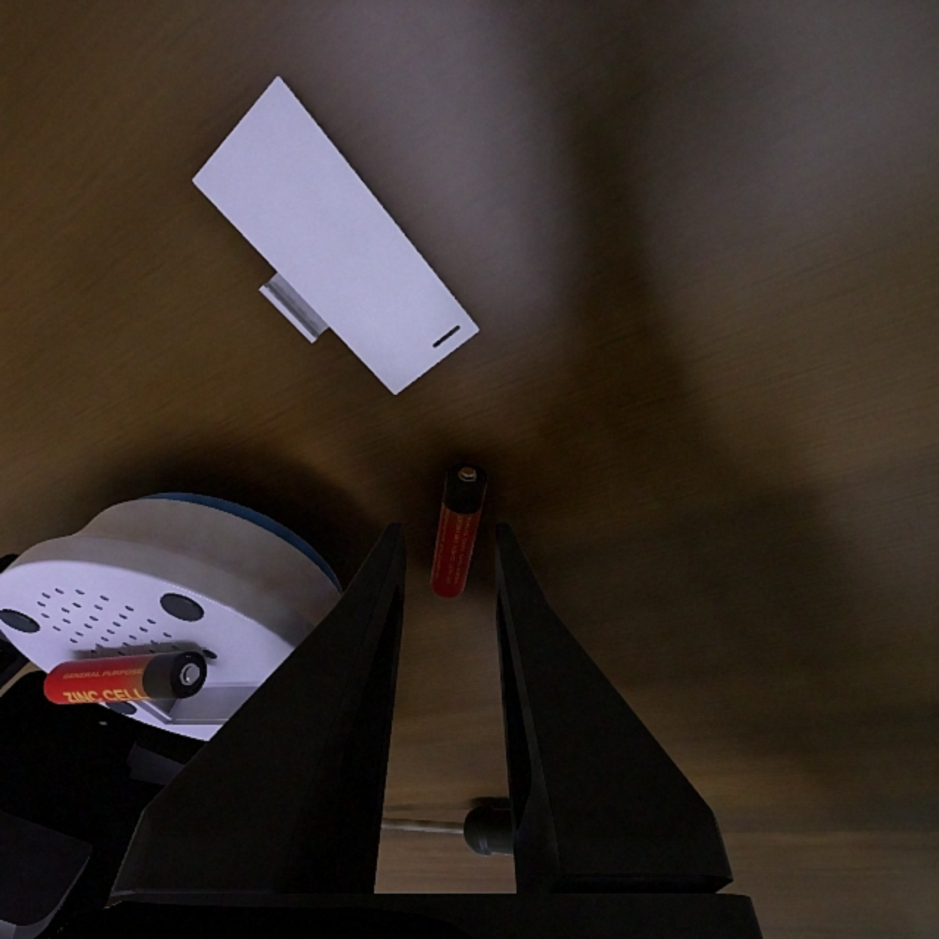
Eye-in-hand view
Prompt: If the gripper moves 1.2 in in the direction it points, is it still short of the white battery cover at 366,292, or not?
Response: no

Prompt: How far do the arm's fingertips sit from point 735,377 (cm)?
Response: 7 cm

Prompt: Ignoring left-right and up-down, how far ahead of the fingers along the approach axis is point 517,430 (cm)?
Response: 1 cm

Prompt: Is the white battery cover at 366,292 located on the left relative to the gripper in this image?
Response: yes

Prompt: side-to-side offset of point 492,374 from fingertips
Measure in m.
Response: right by 0.01 m

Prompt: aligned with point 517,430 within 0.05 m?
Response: yes

